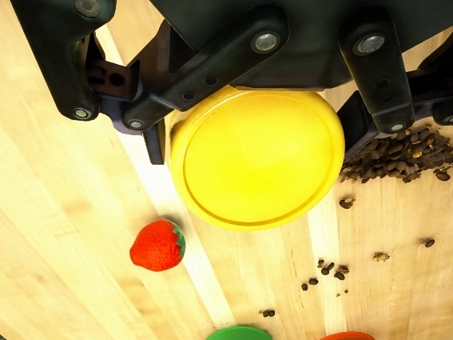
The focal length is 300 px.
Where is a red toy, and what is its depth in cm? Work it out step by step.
Pixel: (147, 252)
Edge pixels: (148, 269), (172, 221)
Apparent size = sqrt((172 - 148)^2 + (269 - 221)^2) = 54 px
Physical size ≈ 4.5 cm
Distance = focal length * physical size / apparent size = 300 * 4.5 / 54 = 25.0 cm
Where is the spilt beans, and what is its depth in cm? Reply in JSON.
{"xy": [398, 146], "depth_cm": 22.7}
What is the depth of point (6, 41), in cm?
19.2
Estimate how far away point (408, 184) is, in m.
0.264
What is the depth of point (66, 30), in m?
0.072
